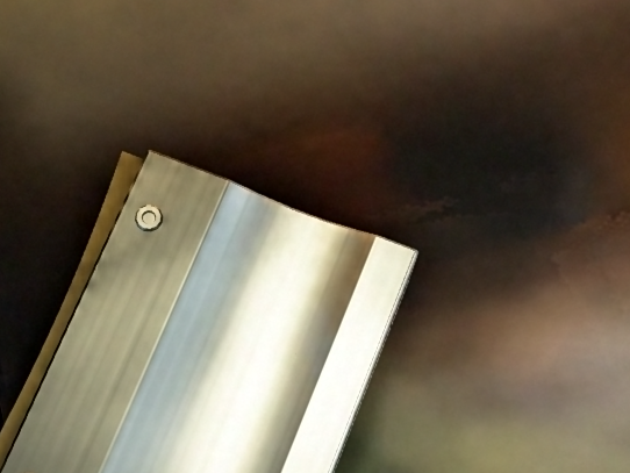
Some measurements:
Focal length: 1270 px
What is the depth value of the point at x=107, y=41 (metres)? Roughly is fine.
0.21

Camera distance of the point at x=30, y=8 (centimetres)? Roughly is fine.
22

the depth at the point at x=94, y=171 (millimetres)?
207

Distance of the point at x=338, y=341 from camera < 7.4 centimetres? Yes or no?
no

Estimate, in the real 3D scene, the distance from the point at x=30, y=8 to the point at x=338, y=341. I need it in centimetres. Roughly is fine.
8

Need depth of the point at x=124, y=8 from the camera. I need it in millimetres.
217

